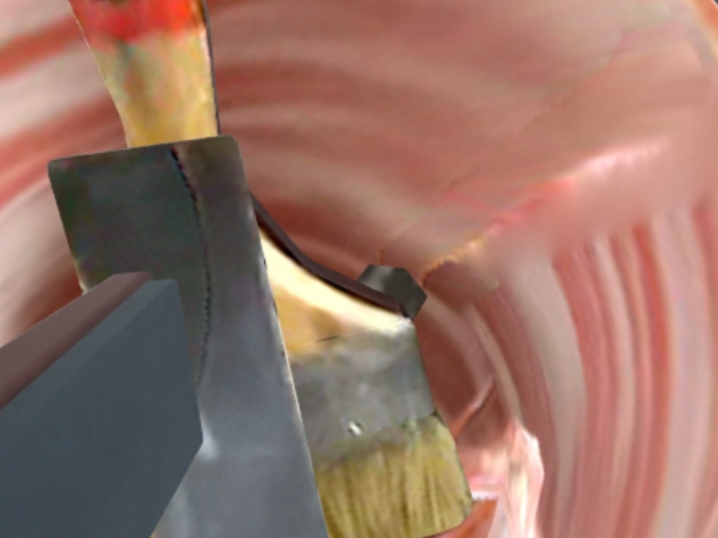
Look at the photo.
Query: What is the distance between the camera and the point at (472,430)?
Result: Somewhere near 30.4 cm.
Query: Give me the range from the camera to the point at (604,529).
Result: About 18.3 cm.
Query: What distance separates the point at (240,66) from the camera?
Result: Maybe 29.0 cm.
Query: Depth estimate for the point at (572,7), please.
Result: Around 20.6 cm.
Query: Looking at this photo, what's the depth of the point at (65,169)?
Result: 23.9 cm, roughly.
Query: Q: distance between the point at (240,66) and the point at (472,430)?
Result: Somewhere around 13.4 cm.
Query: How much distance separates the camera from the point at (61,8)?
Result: Roughly 27.0 cm from the viewpoint.
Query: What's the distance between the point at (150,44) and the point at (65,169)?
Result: Around 3.7 cm, point to point.
